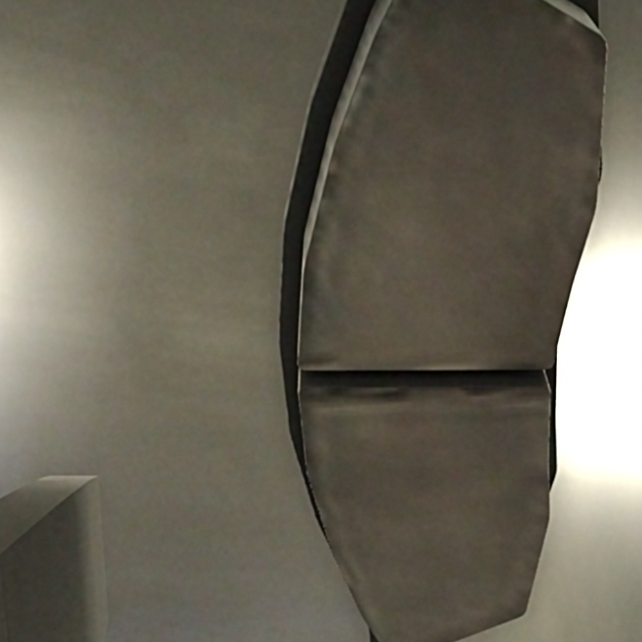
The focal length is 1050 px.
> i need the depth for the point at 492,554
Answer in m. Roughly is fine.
approximately 0.14 m
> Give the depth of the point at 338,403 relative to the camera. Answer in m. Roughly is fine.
approximately 0.13 m
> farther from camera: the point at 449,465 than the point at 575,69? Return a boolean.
true
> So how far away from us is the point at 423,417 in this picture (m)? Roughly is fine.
approximately 0.13 m
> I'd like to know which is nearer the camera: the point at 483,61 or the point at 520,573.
the point at 483,61
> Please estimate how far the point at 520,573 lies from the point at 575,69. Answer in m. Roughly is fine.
approximately 0.07 m
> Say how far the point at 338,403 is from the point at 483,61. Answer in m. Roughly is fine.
approximately 0.05 m
